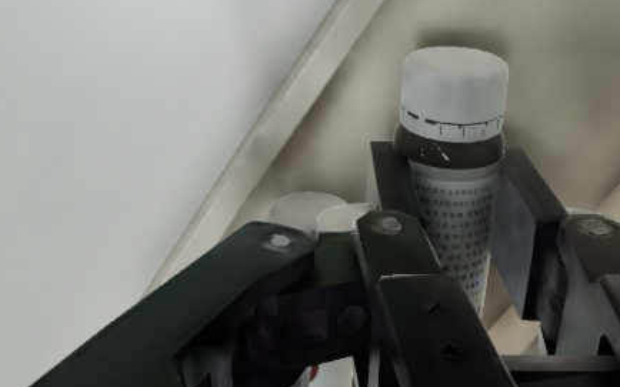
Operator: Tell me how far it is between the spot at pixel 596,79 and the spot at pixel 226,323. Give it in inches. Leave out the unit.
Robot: 4.9
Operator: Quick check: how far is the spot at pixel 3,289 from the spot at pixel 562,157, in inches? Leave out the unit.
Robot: 6.0
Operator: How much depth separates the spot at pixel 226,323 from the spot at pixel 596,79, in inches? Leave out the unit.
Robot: 3.2
